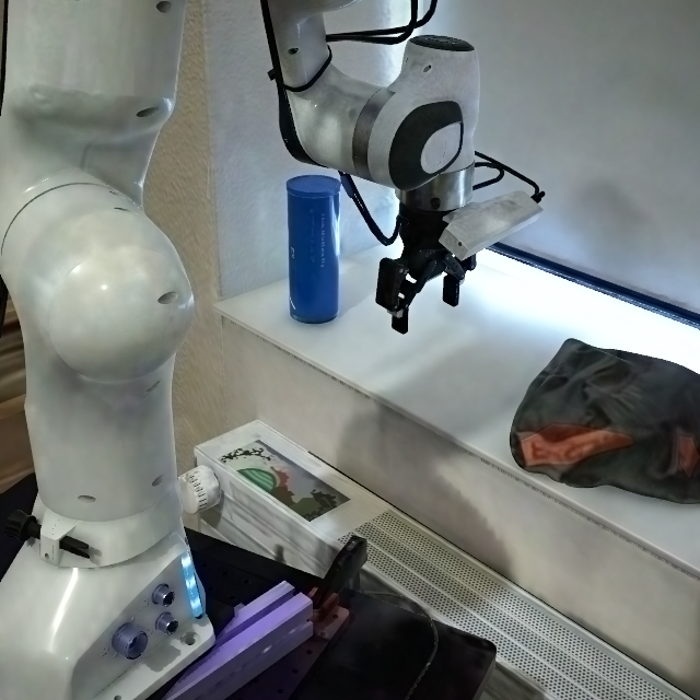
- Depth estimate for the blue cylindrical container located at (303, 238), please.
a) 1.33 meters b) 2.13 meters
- a
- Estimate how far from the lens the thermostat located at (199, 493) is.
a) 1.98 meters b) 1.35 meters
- b
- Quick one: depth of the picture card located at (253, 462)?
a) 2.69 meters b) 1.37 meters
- b
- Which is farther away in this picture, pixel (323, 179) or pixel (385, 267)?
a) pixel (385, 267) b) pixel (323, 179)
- b
